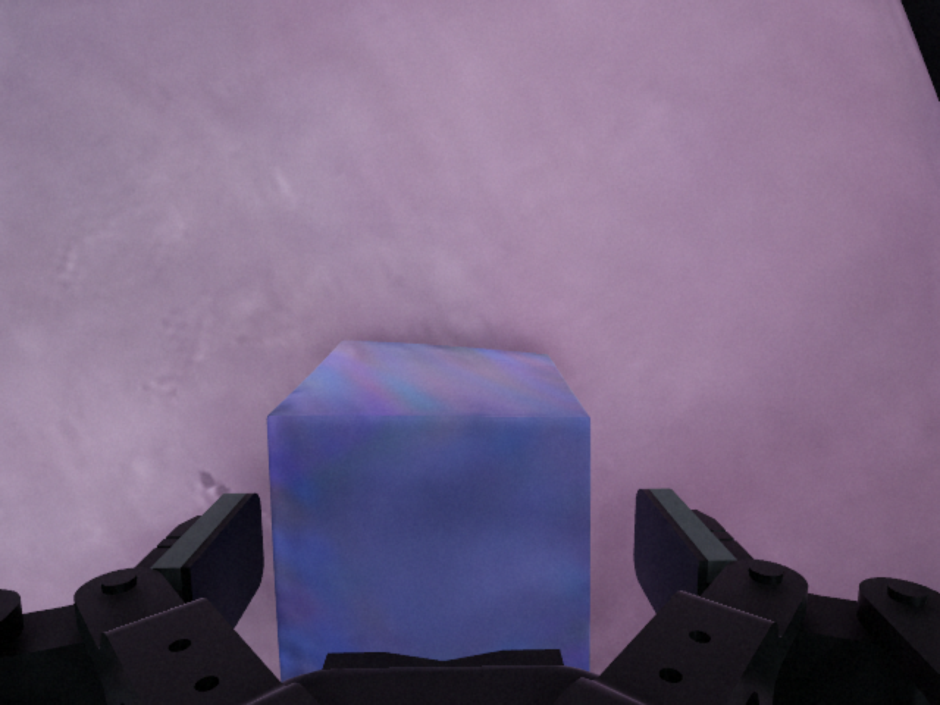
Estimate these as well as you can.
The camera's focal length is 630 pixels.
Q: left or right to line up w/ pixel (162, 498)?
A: The answer is left.
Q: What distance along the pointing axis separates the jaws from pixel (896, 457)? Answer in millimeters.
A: 59 millimeters.
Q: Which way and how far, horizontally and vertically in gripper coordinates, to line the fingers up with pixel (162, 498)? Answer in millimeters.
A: The gripper should go 96 millimeters left and 17 millimeters down.
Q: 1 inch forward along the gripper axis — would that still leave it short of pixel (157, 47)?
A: Yes.
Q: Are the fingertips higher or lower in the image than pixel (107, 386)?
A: In the image, the fingertips appear lower than pixel (107, 386).
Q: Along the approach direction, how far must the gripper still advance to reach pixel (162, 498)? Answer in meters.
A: About 0.059 meters, forward only.
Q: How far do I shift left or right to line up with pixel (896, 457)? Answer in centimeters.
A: About 15.0 centimeters right.
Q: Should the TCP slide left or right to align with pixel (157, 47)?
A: Should be left.
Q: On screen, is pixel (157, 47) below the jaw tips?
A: No.
